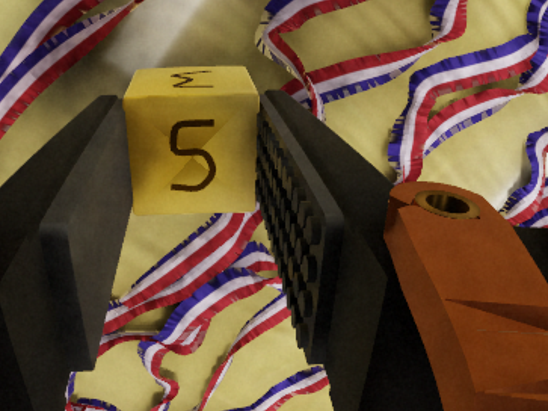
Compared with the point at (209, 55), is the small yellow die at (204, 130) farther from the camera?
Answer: No
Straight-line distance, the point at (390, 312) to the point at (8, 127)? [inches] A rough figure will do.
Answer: 5in
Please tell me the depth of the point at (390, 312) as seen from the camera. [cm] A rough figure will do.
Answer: 4cm
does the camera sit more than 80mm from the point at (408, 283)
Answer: No
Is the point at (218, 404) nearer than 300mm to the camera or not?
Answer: Yes
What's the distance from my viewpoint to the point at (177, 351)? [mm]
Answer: 158mm
